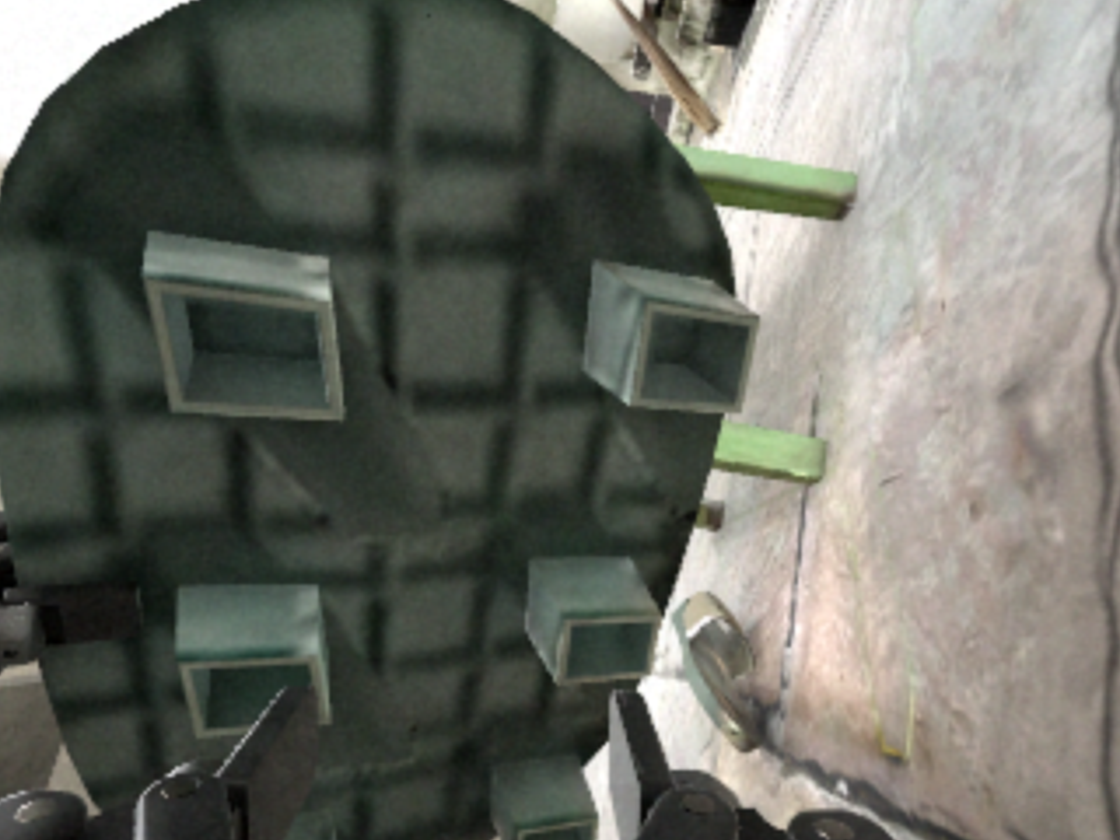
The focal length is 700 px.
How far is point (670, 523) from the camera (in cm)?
30.3
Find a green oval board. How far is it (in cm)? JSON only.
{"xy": [309, 285], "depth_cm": 18.5}
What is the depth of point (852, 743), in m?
0.493
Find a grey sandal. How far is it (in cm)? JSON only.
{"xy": [705, 642], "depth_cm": 77.6}
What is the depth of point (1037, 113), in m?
0.418
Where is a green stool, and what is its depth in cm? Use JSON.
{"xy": [796, 180], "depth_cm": 71.7}
